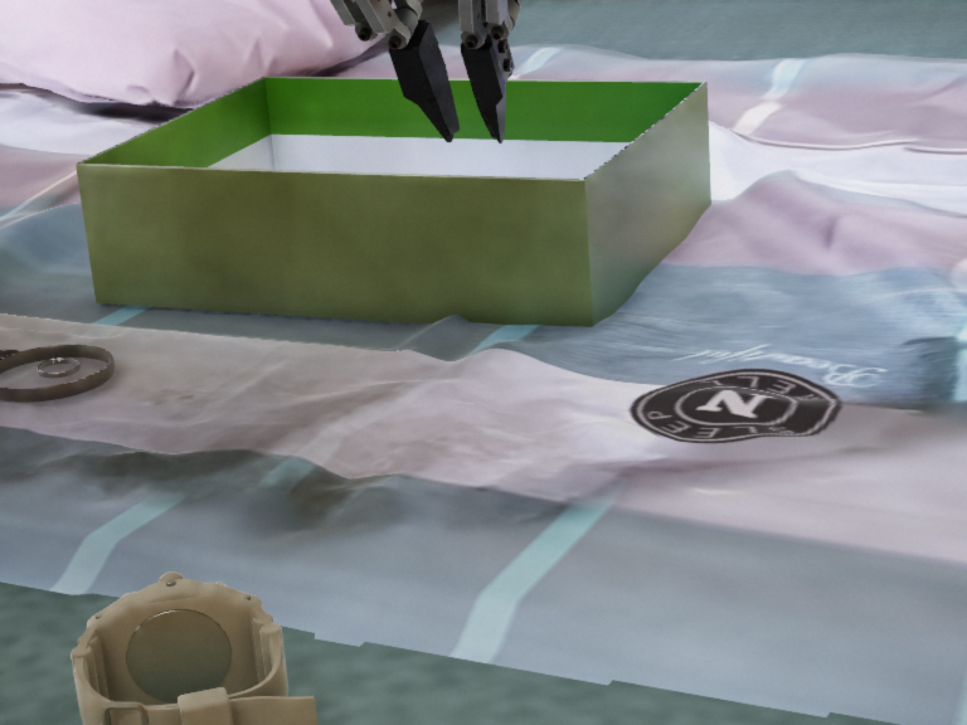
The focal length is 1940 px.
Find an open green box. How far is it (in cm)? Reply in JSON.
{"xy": [281, 156], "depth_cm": 114.9}
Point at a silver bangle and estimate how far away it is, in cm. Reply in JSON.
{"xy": [6, 393], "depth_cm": 86.1}
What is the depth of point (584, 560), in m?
0.663
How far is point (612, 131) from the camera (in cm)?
106.4
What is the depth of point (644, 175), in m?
0.940
